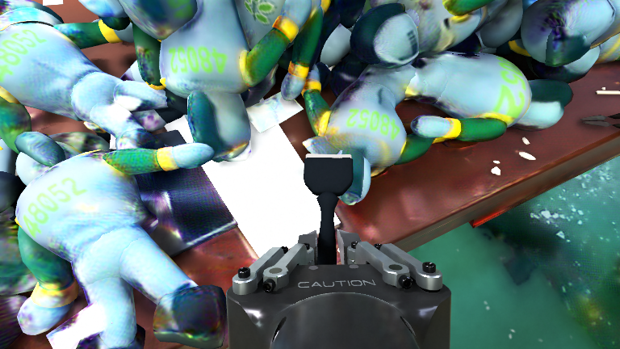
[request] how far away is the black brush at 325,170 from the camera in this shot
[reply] The depth is 24.2 cm.
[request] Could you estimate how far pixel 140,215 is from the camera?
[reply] That's 25.0 cm.
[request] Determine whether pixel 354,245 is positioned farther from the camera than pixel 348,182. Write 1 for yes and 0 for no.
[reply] 0
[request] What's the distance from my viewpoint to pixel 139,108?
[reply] 31.8 cm or so.
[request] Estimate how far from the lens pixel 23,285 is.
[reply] The camera is 27.0 cm from pixel 23,285.
